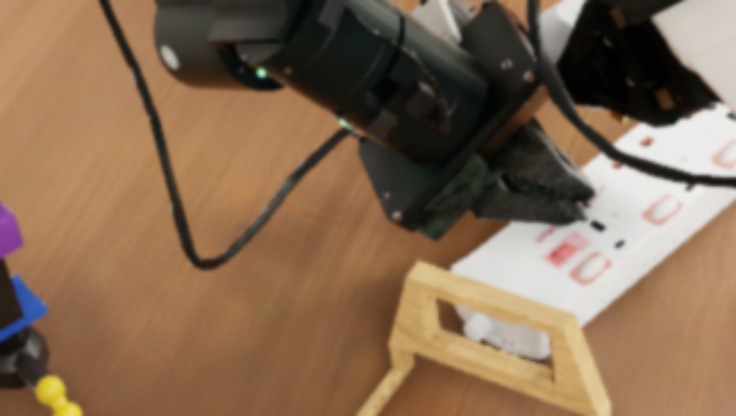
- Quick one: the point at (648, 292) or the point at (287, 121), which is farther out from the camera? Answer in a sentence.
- The point at (287, 121) is farther.
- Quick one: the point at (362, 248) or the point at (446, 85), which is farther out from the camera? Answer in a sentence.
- The point at (362, 248) is farther.
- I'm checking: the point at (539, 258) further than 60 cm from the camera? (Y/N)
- Y
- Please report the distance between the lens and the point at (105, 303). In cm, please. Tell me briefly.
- Roughly 87.6 cm from the viewpoint.
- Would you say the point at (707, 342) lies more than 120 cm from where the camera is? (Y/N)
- N
